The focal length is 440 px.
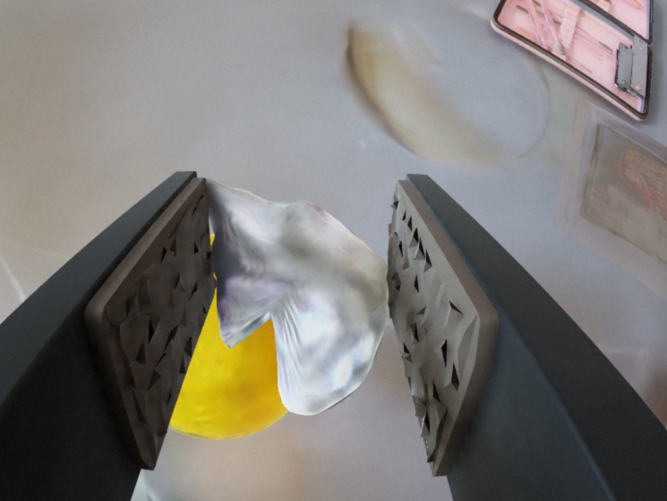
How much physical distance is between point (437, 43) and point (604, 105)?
14.5 centimetres

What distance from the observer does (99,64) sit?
271 millimetres

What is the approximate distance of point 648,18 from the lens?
32.1 cm

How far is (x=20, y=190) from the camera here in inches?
9.56

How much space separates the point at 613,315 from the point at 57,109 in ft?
1.345

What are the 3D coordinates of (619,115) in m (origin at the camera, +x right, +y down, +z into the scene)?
(0.231, -0.106, 0.289)

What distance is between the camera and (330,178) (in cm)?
25.7

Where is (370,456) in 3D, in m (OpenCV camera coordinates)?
(0.020, 0.111, 0.218)

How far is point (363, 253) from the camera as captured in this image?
0.079m

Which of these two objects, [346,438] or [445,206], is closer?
[445,206]

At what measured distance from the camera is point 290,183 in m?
0.255

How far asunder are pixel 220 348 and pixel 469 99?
0.785 feet

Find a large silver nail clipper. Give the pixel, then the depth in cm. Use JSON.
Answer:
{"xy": [637, 90], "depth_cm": 27.9}

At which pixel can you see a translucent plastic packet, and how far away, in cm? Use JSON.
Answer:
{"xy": [629, 199], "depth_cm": 26.2}

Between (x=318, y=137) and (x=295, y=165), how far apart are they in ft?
0.077

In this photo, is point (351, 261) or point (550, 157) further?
point (550, 157)

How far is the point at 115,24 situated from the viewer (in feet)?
0.926

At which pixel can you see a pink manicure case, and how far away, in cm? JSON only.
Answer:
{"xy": [569, 1], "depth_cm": 31.3}

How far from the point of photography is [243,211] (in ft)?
0.251

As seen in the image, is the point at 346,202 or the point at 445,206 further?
the point at 346,202
